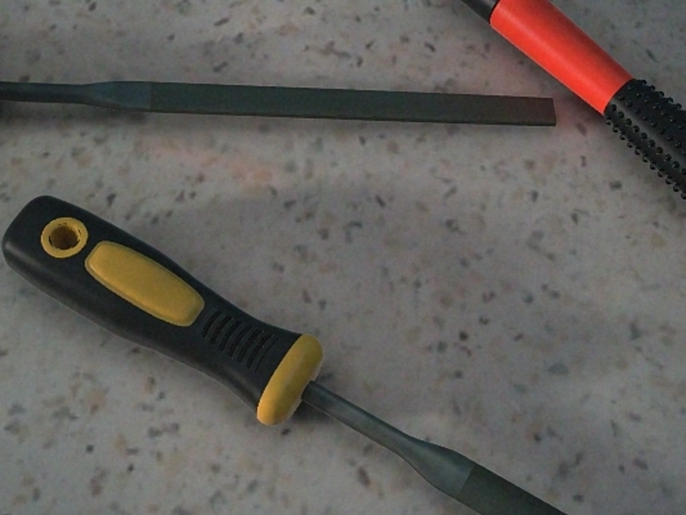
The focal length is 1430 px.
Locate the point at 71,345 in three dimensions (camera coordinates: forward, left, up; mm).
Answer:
(260, 49, -16)

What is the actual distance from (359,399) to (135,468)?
4.2 cm

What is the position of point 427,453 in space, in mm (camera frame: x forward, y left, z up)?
(247, -15, -34)

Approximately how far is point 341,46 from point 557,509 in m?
0.110

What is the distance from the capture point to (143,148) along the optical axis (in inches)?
11.18

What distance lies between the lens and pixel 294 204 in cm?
28.0

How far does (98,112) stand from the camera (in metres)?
0.288

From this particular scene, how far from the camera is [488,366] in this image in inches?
10.41

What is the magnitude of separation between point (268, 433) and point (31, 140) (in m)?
0.078

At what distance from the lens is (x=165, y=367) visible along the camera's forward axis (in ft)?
0.852

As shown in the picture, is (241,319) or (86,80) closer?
(241,319)

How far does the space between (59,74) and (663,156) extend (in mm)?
122

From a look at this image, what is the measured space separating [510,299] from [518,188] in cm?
2.6

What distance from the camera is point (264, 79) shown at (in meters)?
0.295

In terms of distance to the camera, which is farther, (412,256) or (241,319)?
(412,256)

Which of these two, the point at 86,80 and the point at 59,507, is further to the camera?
the point at 86,80

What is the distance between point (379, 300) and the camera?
0.886ft

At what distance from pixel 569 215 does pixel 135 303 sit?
0.292 feet

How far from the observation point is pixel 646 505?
0.828ft

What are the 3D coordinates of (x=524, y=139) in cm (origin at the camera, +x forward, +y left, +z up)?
(29.2, -3.7, 2.4)

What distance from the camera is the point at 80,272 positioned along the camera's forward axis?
0.828 feet
